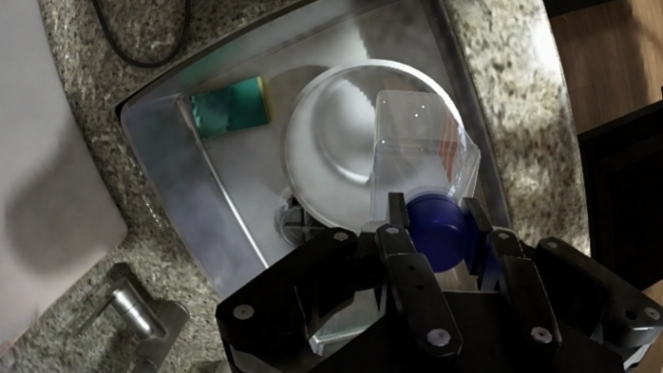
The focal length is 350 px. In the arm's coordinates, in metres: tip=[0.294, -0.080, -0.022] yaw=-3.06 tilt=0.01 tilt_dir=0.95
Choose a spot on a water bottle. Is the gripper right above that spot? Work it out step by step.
Water bottle: pixel (419, 129)
Going straight down, the gripper lands at: (428, 208)
Error right in the image ~ -0.004 m
Error up in the image ~ 0.031 m
Image right, in the arm's axes = (cos(yaw), sin(yaw)) = (cos(-3.06), sin(-3.06)) = (-0.997, -0.082)
Image up, in the arm's axes = (-sin(yaw), cos(yaw)) = (0.082, -0.997)
Move = error right * image right + error up * image up = -0.004 * (-0.997, -0.082) + 0.031 * (0.082, -0.997) = (0.007, -0.031) m
Goal = tip + move = (0.294, -0.080) + (0.007, -0.031) = (0.301, -0.111) m
Length of the move = sqrt(0.007**2 + (-0.031)**2) = 0.032 m
Lined up (within 0.02 m)? 0.032 >= 0.02, so no
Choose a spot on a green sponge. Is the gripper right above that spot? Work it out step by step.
Green sponge: pixel (236, 114)
Going straight down, the gripper lands at: (428, 208)
Error right in the image ~ -0.226 m
Error up in the image ~ -0.018 m (measured parallel to the ground, though from here the point appears above the landing spot)
Image right, in the arm's axes = (cos(yaw), sin(yaw)) = (cos(-3.06), sin(-3.06)) = (-0.997, -0.082)
Image up, in the arm's axes = (-sin(yaw), cos(yaw)) = (0.082, -0.997)
Move = error right * image right + error up * image up = -0.226 * (-0.997, -0.082) + (-0.018) * (0.082, -0.997) = (0.224, 0.036) m
Goal = tip + move = (0.294, -0.080) + (0.224, 0.036) = (0.518, -0.044) m
Length of the move = sqrt(0.224**2 + 0.036**2) = 0.227 m
Lined up (within 0.02 m)? 0.227 >= 0.02, so no
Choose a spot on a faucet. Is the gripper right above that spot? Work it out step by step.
Faucet: pixel (163, 336)
Going straight down, the gripper lands at: (428, 208)
Error right in the image ~ -0.282 m
Error up in the image ~ -0.257 m
Image right, in the arm's axes = (cos(yaw), sin(yaw)) = (cos(-3.06), sin(-3.06)) = (-0.997, -0.082)
Image up, in the arm's axes = (-sin(yaw), cos(yaw)) = (0.082, -0.997)
Move = error right * image right + error up * image up = -0.282 * (-0.997, -0.082) + (-0.257) * (0.082, -0.997) = (0.260, 0.279) m
Goal = tip + move = (0.294, -0.080) + (0.260, 0.279) = (0.554, 0.199) m
Length of the move = sqrt(0.260**2 + 0.279**2) = 0.381 m
Lined up (within 0.02 m)? 0.381 >= 0.02, so no
